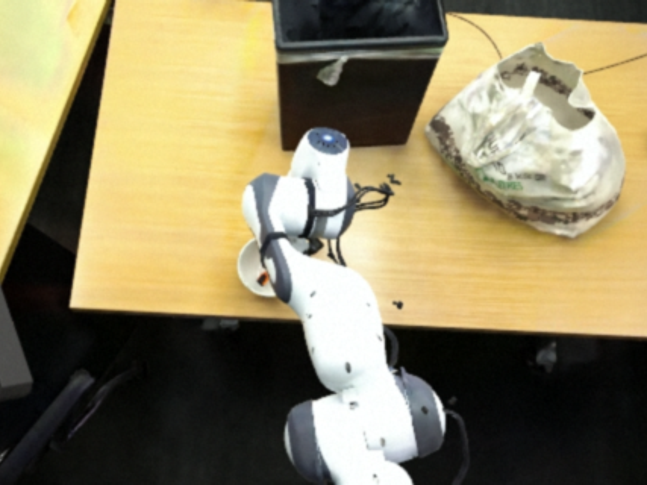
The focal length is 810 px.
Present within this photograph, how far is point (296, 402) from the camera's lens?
7.582ft

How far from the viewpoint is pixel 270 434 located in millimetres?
2278

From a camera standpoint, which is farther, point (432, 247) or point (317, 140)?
point (432, 247)

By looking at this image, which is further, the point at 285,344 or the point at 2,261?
the point at 285,344

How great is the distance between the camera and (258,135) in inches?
69.70

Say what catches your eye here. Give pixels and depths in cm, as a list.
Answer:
- white cloth bag [543,181]: 156.5 cm
- dark trash bin [379,117]: 164.7 cm

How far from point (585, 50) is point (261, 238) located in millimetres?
1054

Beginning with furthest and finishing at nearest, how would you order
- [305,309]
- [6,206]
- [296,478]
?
[296,478], [6,206], [305,309]

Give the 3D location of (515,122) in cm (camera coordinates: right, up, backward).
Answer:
(38.1, 23.8, -160.1)

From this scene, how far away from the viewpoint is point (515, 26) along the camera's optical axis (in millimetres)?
1897

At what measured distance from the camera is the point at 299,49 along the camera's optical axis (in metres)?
1.379

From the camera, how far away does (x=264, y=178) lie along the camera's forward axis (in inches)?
50.58

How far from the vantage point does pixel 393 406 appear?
105.5 cm

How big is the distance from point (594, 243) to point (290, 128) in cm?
69.2

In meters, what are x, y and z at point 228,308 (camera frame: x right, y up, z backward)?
(-0.194, -0.134, -1.639)

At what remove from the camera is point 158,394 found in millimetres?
2298

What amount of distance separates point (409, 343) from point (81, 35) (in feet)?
4.088

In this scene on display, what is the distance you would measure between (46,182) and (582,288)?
64.64 inches
